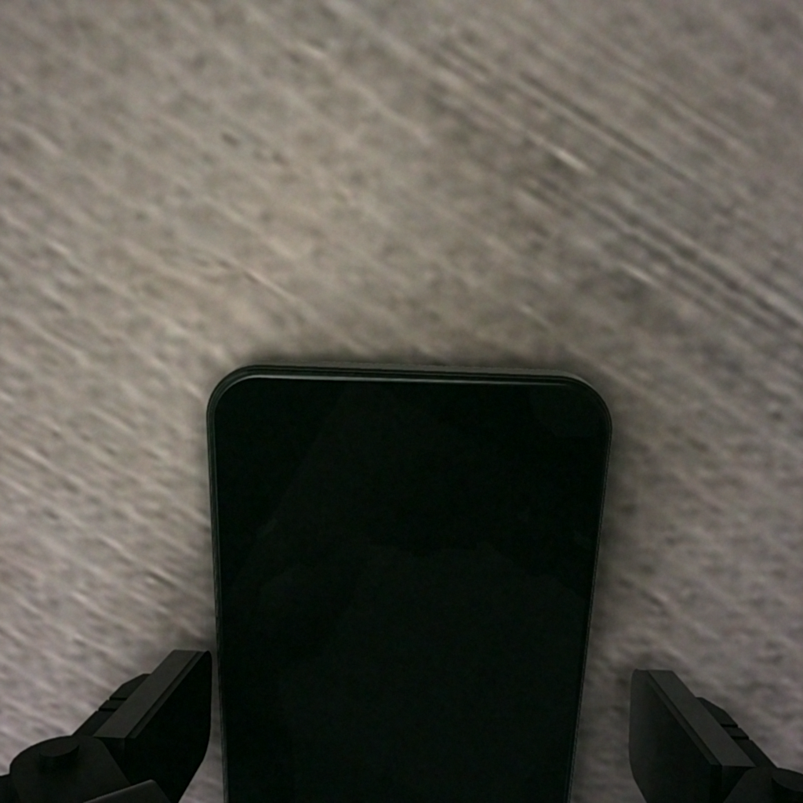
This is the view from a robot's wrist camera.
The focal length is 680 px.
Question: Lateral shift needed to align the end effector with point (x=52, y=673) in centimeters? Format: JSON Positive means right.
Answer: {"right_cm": -8.2}

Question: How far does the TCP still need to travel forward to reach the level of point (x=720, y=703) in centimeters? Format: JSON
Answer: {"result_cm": 0.6}

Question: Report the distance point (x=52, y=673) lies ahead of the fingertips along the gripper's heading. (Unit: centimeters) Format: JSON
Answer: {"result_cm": 0.5}

